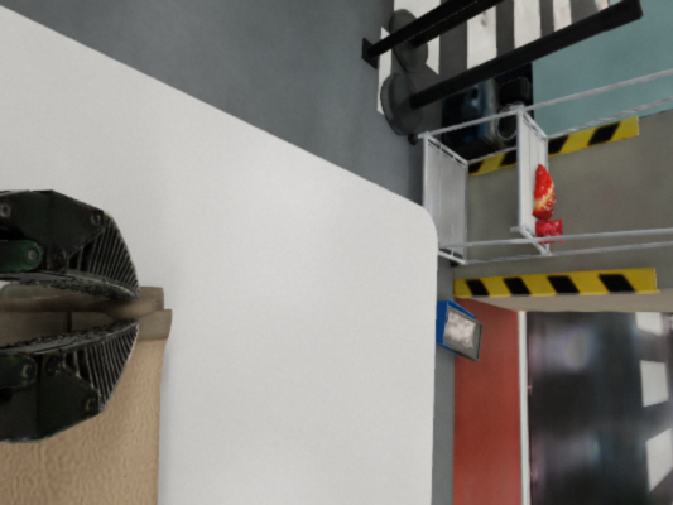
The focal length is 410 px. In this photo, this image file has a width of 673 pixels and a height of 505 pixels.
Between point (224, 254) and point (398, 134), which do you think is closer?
point (224, 254)

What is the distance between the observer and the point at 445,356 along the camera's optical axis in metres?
2.016

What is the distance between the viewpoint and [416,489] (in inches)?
16.38

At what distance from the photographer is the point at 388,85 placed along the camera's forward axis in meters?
1.842

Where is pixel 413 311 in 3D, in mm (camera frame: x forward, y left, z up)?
(442, -81, -62)

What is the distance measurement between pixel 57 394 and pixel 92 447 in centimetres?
8.4

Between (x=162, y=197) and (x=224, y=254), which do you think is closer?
(x=162, y=197)

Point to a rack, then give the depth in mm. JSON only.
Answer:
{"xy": [441, 193], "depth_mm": 1974}

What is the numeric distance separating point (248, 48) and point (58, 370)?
1.401 metres

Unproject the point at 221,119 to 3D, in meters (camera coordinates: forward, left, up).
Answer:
(0.295, 0.084, 0.097)

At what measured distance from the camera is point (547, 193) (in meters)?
1.697

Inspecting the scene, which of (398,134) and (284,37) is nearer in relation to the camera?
(284,37)

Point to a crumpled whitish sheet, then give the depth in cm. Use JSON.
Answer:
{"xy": [458, 333], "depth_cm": 194.6}

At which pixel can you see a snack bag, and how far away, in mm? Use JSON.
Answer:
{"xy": [546, 205], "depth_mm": 1700}

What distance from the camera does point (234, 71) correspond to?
127.1 centimetres

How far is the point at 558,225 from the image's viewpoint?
1701 mm

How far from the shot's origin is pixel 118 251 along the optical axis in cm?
16.0

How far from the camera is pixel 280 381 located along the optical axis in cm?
31.1

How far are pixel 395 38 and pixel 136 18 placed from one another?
3.340 ft

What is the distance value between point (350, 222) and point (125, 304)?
0.771 ft
